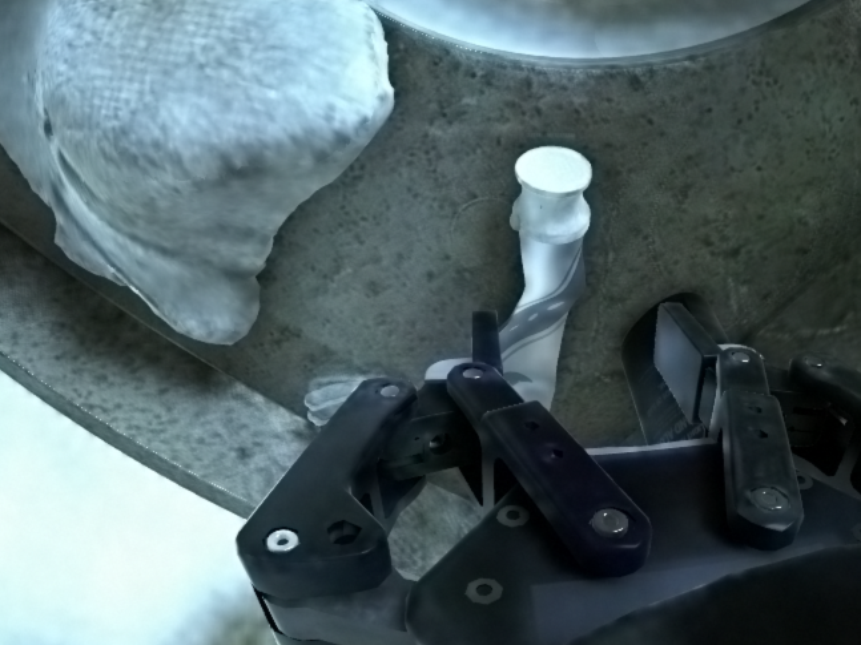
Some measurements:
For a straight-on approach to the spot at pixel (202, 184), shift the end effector 13.3cm left and 4.5cm up.
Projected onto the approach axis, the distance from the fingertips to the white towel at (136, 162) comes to 2.4cm.
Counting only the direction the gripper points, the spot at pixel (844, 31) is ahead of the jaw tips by 7.7cm.
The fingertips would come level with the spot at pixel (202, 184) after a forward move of 3.2cm.
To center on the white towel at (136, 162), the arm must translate left.
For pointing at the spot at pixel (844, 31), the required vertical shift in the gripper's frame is up.
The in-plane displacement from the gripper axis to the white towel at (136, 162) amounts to 15.7cm left and 5.6cm up.
